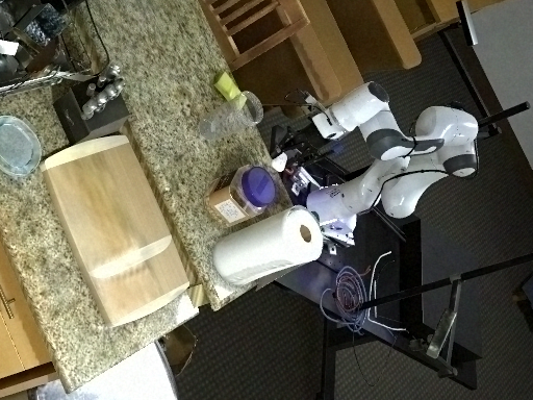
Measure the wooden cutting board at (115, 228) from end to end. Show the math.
Actual span ≈ 49.1 cm
Opposite edges: (79, 143), (151, 312)
Span in pixels = √((151 − 79)² + (312 − 143)²) = 184 px
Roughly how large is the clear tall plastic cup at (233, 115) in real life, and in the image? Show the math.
Actual span ≈ 19.6 cm
Opposite edges: (201, 132), (260, 102)
Span in pixels = √((260 − 201)² + (132 − 102)²) = 66 px
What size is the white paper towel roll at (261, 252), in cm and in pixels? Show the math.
Actual span ≈ 31.4 cm
Opposite edges: (219, 274), (319, 224)
Span in pixels = √((319 − 219)² + (274 − 224)²) = 112 px
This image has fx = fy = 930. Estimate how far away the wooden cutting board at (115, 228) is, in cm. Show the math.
Depth = focal length × actual span ÷ span in pixels = 930 × 49.1 ÷ 184 = 248.2 cm
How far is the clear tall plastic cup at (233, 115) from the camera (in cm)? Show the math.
Depth = focal length × actual span ÷ span in pixels = 930 × 19.6 ÷ 66 = 276.2 cm
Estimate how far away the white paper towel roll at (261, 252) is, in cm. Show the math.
Depth = focal length × actual span ÷ span in pixels = 930 × 31.4 ÷ 112 = 260.7 cm
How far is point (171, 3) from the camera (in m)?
2.881
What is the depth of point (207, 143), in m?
2.750
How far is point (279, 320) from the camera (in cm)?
409.7
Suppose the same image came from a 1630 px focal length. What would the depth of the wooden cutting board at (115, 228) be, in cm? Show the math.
Depth = focal length × actual span ÷ span in pixels = 1630 × 49.1 ÷ 184 = 435.0 cm
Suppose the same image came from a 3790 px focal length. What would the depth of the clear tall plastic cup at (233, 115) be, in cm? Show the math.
Depth = focal length × actual span ÷ span in pixels = 3790 × 19.6 ÷ 66 = 1125.5 cm
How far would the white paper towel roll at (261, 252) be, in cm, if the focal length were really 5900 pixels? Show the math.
Depth = focal length × actual span ÷ span in pixels = 5900 × 31.4 ÷ 112 = 1654.1 cm
